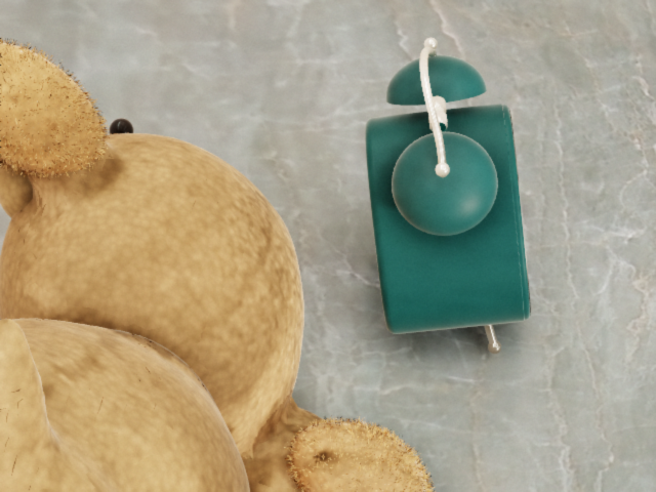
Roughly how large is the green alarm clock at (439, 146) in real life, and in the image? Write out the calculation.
True size ~ 10.7 cm
Edge pixels: (429, 38), (458, 327)
Size in the image = sqrt((458 - 429)**2 + (327 - 38)**2) = 290 px
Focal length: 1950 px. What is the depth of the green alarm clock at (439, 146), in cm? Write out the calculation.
Depth = focal length * true size / size in the image = 1950 * 10.7 / 290 = 71.9 cm
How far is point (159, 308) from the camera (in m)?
0.626
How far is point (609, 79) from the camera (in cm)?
85.4
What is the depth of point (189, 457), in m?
0.565
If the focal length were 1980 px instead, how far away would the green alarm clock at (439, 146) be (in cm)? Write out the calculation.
Depth = focal length * true size / size in the image = 1980 * 10.7 / 290 = 73.1 cm
